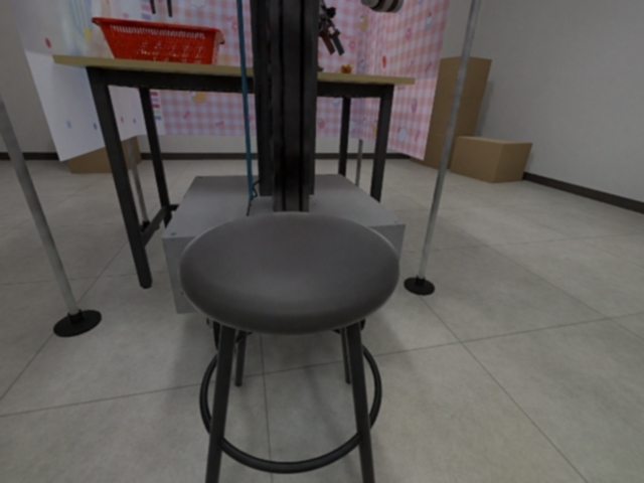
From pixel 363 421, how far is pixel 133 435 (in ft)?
1.699

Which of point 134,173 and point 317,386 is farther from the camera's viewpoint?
point 134,173

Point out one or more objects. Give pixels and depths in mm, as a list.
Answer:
- red plastic basket [209,45]: 960 mm
- stool [304,280]: 362 mm

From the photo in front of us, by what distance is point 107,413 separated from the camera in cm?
68.8

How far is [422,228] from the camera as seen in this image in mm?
1792

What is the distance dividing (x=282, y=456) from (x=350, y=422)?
16.5cm

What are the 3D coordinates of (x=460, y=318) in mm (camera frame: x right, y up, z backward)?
(475, -264, -1045)

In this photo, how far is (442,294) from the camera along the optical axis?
3.855 feet

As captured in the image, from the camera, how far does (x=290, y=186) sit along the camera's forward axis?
68.7 cm

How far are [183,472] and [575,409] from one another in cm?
89.9

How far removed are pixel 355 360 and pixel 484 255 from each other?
1316 mm

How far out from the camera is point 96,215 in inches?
70.32

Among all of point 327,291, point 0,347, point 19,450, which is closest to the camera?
point 327,291

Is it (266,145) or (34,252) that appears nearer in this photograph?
(266,145)

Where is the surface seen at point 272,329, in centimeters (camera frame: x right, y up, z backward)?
(-5.3, -9.5, -32.7)

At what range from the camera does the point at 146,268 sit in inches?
43.37

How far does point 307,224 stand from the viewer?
520mm

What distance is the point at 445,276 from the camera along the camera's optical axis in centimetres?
130.2
